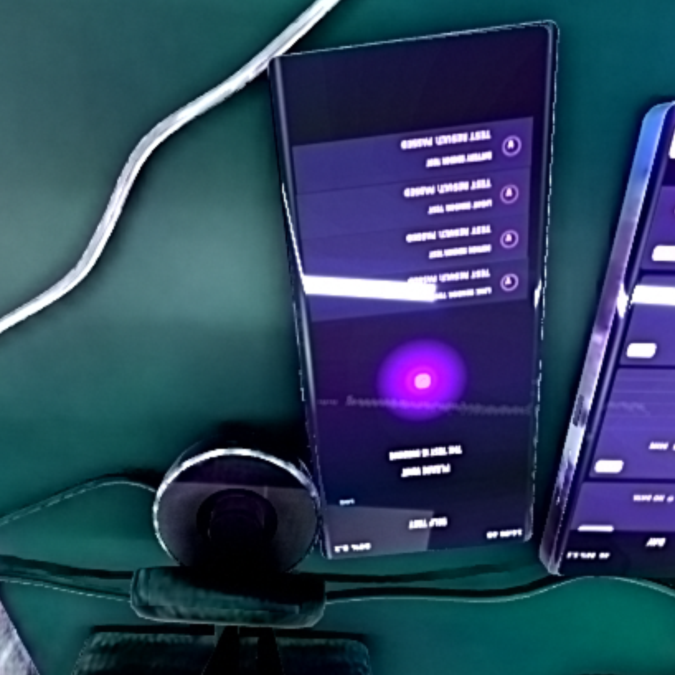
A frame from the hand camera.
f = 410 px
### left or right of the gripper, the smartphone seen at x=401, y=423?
For the smartphone seen at x=401, y=423, it's right.

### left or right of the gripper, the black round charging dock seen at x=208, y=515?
For the black round charging dock seen at x=208, y=515, it's left.

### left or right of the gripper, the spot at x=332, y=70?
For the spot at x=332, y=70, it's right.

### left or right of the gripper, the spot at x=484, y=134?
For the spot at x=484, y=134, it's right.

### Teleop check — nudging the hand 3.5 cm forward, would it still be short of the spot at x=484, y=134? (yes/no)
No.

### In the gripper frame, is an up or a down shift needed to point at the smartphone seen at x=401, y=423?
In the gripper frame, the vertical direction toward the smartphone seen at x=401, y=423 is up.

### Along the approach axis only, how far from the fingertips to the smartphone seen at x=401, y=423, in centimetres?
3.1 cm in the pointing direction.

